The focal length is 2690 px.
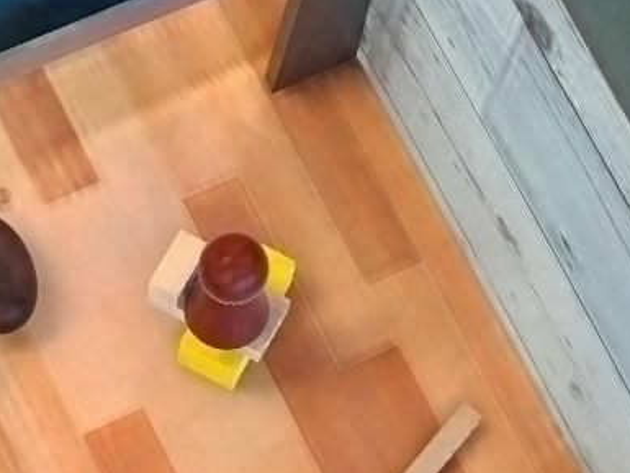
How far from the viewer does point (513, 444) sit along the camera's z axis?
123.6 cm

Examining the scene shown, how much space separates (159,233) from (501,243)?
0.164 meters

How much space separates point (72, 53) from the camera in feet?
4.209

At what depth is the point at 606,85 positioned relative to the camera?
39.42 inches

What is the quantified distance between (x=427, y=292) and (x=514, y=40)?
0.212 m

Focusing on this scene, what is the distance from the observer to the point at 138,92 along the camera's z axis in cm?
127.9

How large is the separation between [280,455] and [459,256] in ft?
0.425

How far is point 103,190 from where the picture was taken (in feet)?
4.137

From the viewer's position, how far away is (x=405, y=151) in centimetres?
128.1

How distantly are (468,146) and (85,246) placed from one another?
0.190m

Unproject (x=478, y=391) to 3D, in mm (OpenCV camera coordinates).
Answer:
(76, 72, 1243)

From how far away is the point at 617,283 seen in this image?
108.1 centimetres

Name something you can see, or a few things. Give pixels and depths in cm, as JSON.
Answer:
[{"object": "light wooden stick", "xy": [465, 414], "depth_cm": 122.7}, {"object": "dark brown egg", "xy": [5, 267], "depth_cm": 120.3}, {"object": "plain wooden block", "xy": [184, 251], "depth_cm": 119.1}]

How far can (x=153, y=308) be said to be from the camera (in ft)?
4.080

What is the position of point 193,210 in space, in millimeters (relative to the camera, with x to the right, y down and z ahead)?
(-57, -12, 1261)
